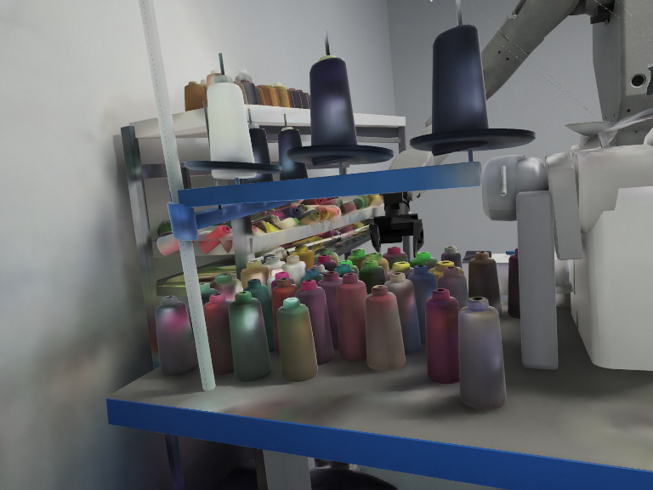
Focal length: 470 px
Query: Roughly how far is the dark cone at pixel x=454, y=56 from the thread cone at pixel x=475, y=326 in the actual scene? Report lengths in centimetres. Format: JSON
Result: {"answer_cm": 30.3}
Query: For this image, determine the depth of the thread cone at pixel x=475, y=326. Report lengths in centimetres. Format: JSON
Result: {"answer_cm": 55.8}
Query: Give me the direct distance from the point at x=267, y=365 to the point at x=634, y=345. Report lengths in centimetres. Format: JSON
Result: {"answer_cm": 51.6}
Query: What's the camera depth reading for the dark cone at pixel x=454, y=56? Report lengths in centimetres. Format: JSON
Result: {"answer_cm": 45.5}
